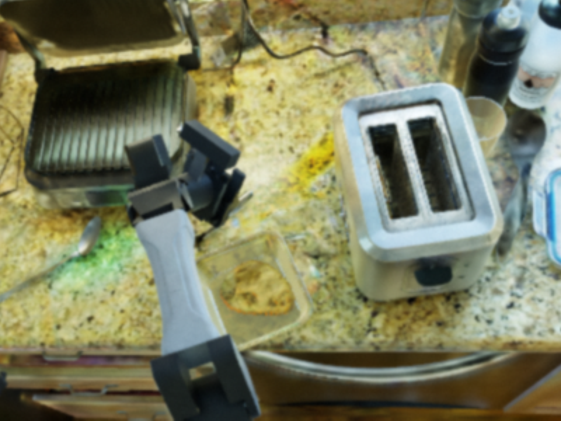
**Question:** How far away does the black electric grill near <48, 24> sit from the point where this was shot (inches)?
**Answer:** 42.6 in

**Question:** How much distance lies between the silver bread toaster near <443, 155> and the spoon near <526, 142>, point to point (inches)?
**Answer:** 9.8 in

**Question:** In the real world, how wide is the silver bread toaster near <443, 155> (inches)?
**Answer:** 8.1 in

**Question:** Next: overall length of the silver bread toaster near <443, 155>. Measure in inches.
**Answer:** 11.9 in

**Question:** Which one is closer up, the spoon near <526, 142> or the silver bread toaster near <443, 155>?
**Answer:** The silver bread toaster

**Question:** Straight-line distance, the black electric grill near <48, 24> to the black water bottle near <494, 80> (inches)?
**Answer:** 29.2 in

